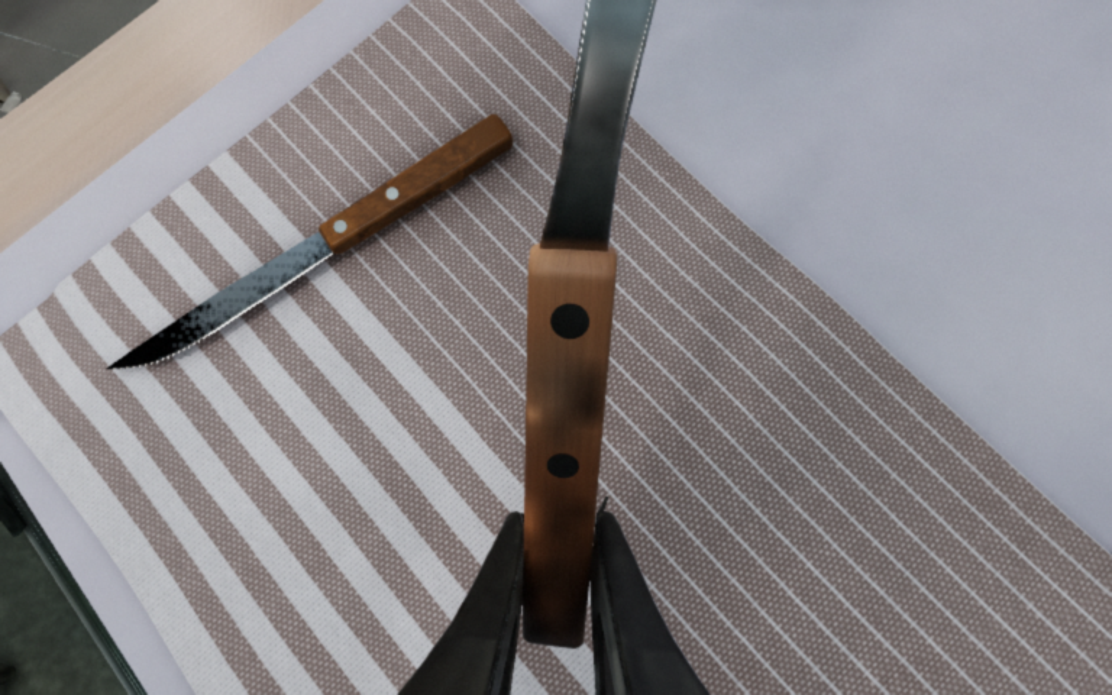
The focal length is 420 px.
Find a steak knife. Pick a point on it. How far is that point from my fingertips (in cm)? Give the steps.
Where the fingertips would meet: at (560, 528), depth: about 9.9 cm
Steak knife: at (226, 306), depth: about 18.5 cm
Forward = object depth - fingertip depth = 18.5 - 9.9 = 8.6 cm
Right of the fingertips: about -14.7 cm
Down from the fingertips: about -6.1 cm
Straight-line distance = sqrt(forward^2 + right^2 + down^2) = sqrt(8.6^2 + (-14.7)^2 + (-6.1)^2) = 18.1 cm
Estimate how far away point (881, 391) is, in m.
0.175
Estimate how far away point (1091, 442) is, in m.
0.171
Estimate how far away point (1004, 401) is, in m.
0.175
